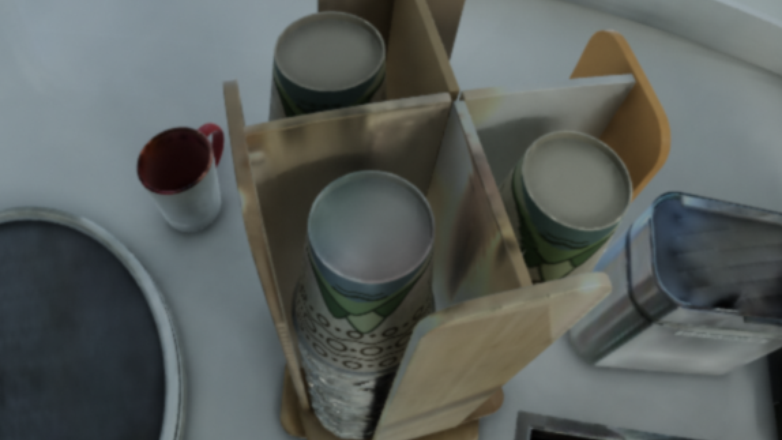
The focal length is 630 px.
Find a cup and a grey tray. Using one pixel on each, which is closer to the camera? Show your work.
Cup: at (379, 299), depth: about 28.6 cm
Grey tray: at (93, 406), depth: about 59.4 cm
Comparison: 28.6 < 59.4
Closer: cup
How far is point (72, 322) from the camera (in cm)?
61.9
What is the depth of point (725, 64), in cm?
101.4
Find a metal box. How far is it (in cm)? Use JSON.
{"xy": [720, 278], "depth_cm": 57.8}
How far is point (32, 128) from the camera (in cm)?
71.4
